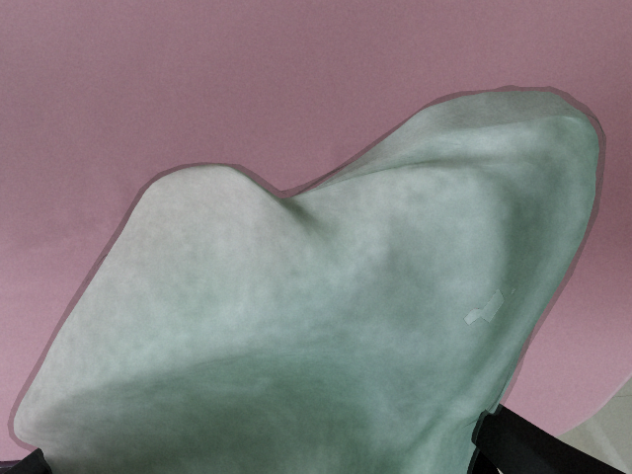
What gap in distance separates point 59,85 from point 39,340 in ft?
0.37

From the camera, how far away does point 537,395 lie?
0.840 feet

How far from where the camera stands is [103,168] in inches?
5.21

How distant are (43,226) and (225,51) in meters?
0.09

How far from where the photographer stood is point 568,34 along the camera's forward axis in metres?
0.12

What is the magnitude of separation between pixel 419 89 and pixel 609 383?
0.24 m

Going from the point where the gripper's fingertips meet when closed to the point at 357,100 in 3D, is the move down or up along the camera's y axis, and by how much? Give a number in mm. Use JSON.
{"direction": "up", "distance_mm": 85}

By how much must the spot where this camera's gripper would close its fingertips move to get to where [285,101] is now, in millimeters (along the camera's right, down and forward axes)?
(-2, -83, 20)

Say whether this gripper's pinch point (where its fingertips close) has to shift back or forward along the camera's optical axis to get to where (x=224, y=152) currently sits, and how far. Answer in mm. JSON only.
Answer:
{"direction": "forward", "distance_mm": 28}

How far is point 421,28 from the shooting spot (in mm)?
118

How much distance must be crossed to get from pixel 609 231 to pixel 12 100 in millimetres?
220

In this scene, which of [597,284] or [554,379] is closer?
[597,284]

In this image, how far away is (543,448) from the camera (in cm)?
7.2

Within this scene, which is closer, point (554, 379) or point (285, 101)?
point (285, 101)

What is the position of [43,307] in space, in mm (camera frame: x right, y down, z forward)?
(-107, 28, 165)

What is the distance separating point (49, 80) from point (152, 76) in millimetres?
27

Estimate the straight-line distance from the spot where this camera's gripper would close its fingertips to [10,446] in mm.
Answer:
205

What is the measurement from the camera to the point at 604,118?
5.64 inches

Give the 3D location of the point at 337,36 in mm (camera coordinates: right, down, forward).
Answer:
(6, -56, 117)

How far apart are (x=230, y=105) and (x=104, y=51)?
35mm

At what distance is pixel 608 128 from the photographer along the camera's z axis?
0.478 feet

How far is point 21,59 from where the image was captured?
0.11 m

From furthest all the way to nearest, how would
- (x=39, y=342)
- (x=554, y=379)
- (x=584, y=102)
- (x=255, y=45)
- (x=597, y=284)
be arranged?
1. (x=554, y=379)
2. (x=597, y=284)
3. (x=39, y=342)
4. (x=584, y=102)
5. (x=255, y=45)

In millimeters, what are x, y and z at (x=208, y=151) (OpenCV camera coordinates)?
(-34, -27, 133)

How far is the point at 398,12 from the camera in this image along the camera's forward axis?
0.377 ft

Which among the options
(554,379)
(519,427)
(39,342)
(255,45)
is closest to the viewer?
(519,427)

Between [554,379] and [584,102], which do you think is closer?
[584,102]
